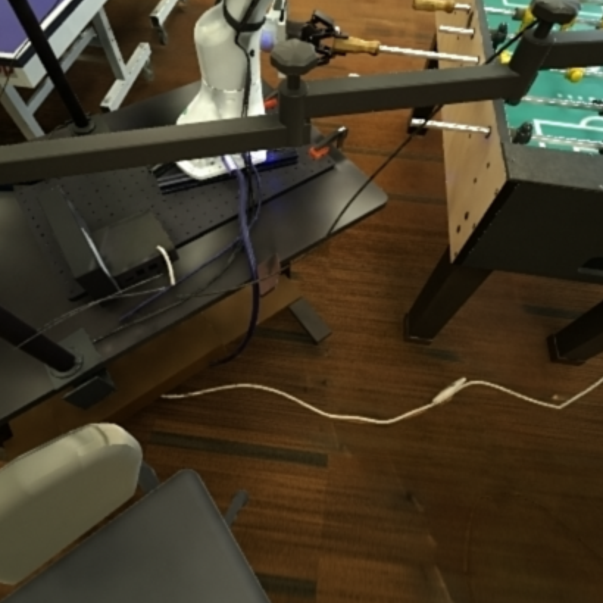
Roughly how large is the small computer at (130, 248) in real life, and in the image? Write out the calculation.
Actual span ≈ 11.2 cm
Endpoints: (104, 261), (164, 232)
Span in the image = sqrt((164 - 104)^2 + (261 - 232)^2) = 67 px
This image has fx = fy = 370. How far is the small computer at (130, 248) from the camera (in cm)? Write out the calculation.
Depth = focal length * actual span / span in the image = 370 * 11.2 / 67 = 61.9 cm
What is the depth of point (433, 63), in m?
1.795
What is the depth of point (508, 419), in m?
1.363
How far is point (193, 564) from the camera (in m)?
0.715
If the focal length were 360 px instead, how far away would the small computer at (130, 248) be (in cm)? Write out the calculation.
Depth = focal length * actual span / span in the image = 360 * 11.2 / 67 = 60.2 cm
